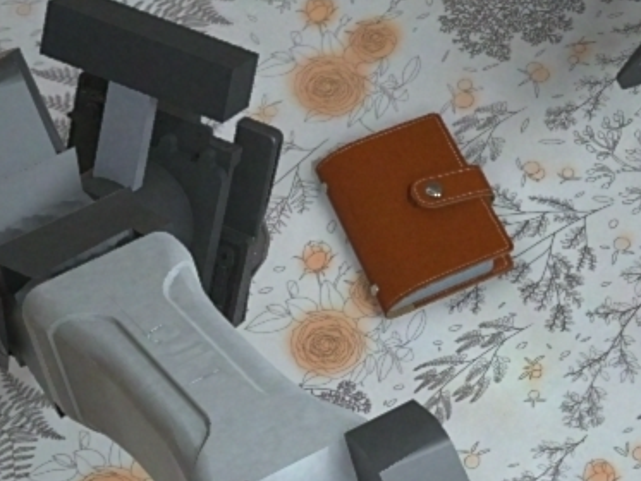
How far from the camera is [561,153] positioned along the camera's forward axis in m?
1.392

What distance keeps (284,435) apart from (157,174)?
0.314 meters

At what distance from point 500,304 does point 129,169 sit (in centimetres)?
33.1

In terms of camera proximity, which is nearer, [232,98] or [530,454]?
[232,98]

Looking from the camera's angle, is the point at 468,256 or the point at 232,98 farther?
the point at 468,256

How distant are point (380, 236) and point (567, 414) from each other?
0.463ft

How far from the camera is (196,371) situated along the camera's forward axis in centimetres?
84.1

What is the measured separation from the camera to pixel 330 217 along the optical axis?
53.91 inches

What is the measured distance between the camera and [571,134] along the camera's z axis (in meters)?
1.399

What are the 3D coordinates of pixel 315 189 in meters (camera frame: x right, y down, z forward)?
(-0.003, -0.028, 1.380)

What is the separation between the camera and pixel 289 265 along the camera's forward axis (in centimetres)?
135.2

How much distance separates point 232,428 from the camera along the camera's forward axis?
0.806 metres

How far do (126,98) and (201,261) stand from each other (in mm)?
90

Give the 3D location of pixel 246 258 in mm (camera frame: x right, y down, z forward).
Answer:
(-33, 8, 1113)

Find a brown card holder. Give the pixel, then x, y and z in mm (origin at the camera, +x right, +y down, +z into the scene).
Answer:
[433,200], at (61, -22, 1342)

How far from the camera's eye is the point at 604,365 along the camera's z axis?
1314 millimetres

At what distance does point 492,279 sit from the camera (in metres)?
1.345
